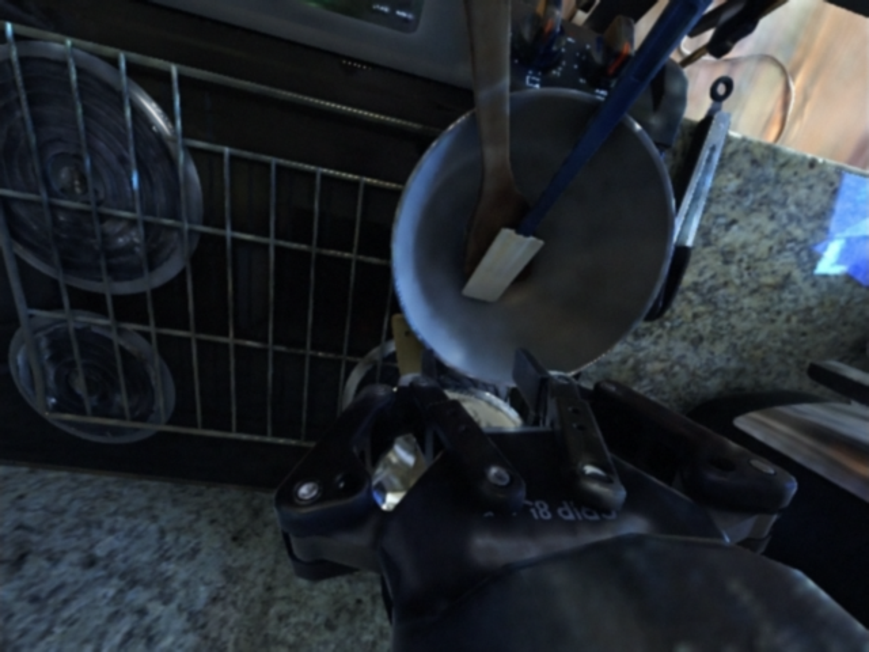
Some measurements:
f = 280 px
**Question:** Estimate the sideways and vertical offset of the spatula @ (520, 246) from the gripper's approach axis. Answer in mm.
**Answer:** 56 millimetres right / 62 millimetres up

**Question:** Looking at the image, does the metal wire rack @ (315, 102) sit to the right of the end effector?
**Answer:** No

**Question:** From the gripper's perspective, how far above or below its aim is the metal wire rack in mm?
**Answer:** 190 millimetres up

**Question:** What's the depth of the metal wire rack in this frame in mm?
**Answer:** Roughly 261 millimetres

